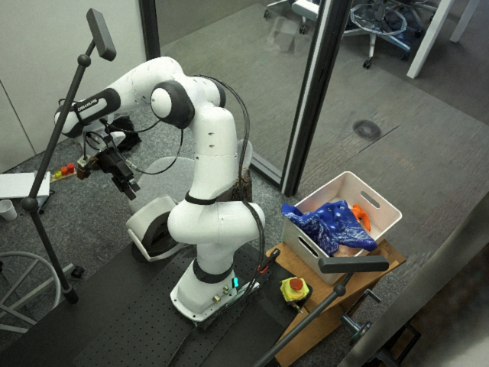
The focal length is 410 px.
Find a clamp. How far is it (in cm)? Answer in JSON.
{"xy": [269, 260], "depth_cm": 142.9}
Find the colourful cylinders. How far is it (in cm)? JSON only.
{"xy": [57, 173], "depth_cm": 258.6}
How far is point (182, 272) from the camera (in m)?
1.40
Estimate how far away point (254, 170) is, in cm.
273.2
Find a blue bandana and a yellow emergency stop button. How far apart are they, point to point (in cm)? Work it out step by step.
Blue bandana: at (338, 217), depth ≈ 152.7 cm
Yellow emergency stop button: at (293, 294), depth ≈ 132.1 cm
Difference in the image plane ≈ 30.0 cm
Depth difference = 152.7 - 132.1 = 20.6 cm
Total distance = √(difference in the image plane² + depth difference²) = √(30.0² + 20.6²) = 36.4 cm
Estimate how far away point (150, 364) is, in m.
1.21
